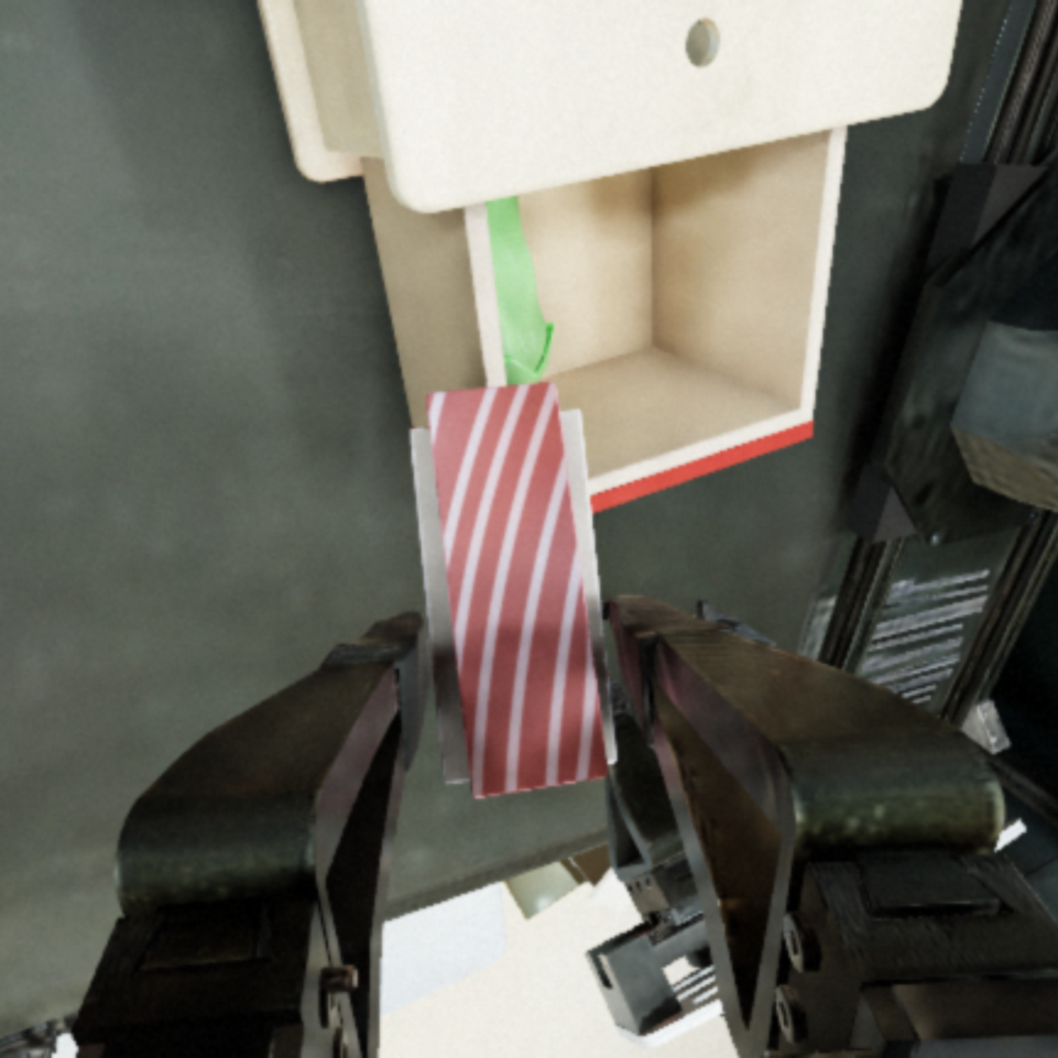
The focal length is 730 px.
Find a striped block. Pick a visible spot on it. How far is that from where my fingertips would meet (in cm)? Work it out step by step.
Where the fingertips would meet: pixel (513, 619), depth ≈ 15.1 cm
Striped block: pixel (532, 743), depth ≈ 13.0 cm
Ahead = object depth - fingertip depth = 13.0 - 15.1 = -2.1 cm
Right of the fingertips ≈ 0.2 cm
Down from the fingertips ≈ 2.0 cm
Total distance = √(ahead² + right² + down²) = √((-2.1)² + 0.2² + 2.0²) = 2.9 cm
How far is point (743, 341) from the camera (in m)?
0.254
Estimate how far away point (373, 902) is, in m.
0.104
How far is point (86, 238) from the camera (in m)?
0.223
